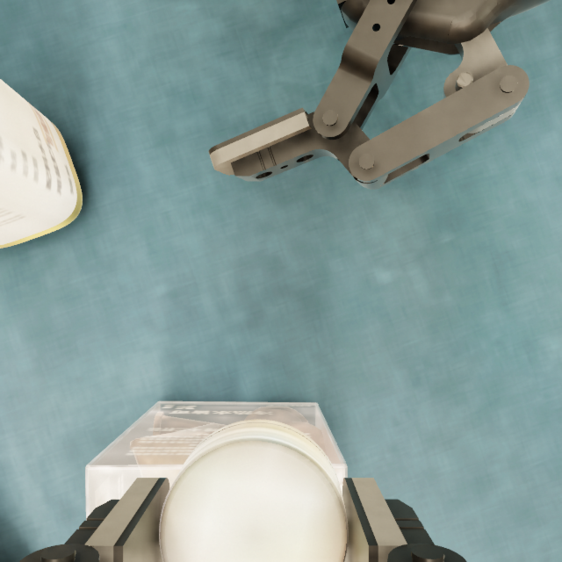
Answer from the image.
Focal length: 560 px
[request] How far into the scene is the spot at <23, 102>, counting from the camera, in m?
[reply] Roughly 0.240 meters.
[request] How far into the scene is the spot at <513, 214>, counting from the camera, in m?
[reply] Roughly 0.293 meters.
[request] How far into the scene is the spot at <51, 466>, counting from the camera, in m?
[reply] Roughly 0.283 meters.
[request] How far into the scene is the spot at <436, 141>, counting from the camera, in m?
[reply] Roughly 0.176 meters.
